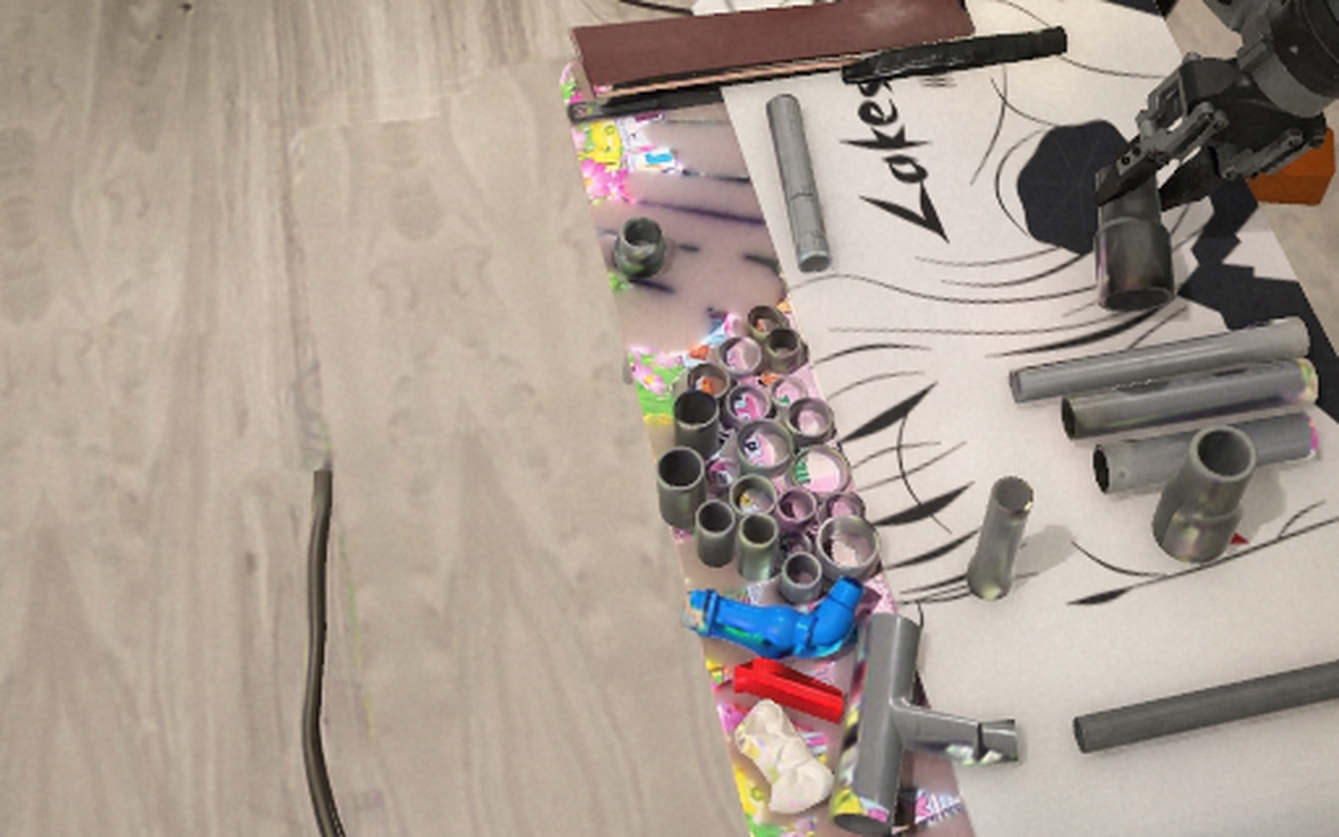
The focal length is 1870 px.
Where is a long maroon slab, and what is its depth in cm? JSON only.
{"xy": [662, 48], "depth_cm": 121.0}
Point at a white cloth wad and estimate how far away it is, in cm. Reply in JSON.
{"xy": [762, 744], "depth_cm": 95.2}
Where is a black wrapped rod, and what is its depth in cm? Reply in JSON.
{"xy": [1008, 48], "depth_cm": 120.5}
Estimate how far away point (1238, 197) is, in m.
1.149
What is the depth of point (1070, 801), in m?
0.945
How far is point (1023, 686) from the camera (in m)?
0.979
